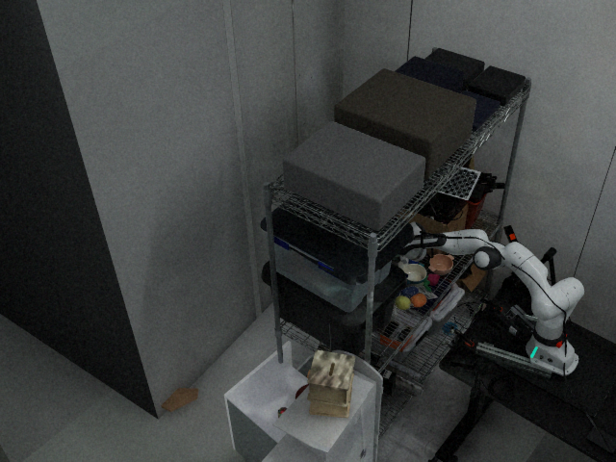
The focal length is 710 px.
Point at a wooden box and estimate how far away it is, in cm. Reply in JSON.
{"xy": [323, 372], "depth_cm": 280.0}
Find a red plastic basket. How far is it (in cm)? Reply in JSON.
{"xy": [473, 214], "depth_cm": 377.6}
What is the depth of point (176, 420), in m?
3.885
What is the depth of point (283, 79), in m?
3.652
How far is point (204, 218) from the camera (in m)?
3.532
